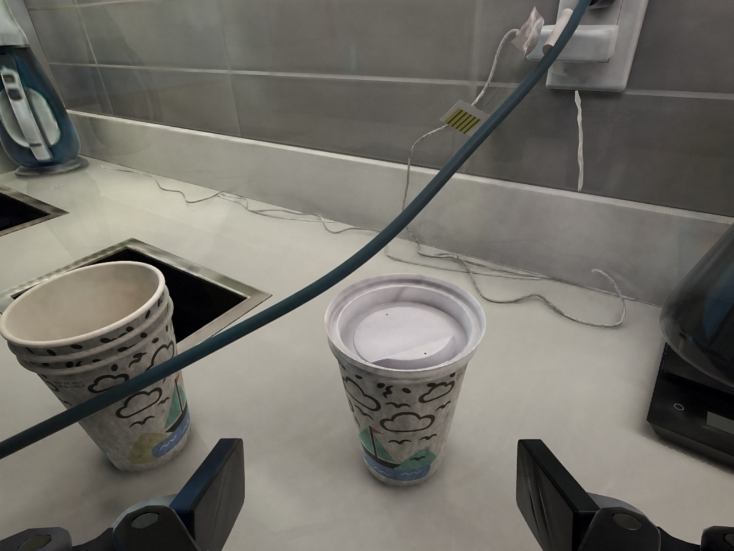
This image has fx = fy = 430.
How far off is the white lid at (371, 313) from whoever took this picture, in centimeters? It's 28.1 centimeters away.
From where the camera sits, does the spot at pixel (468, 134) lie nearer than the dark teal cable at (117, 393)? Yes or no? no
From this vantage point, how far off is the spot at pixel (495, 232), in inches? It's about 20.3 inches away.
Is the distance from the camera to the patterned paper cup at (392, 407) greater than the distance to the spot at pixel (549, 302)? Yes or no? no
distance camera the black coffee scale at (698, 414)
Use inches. Its depth is about 12.2 inches.
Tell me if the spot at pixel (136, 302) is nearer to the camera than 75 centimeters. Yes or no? yes
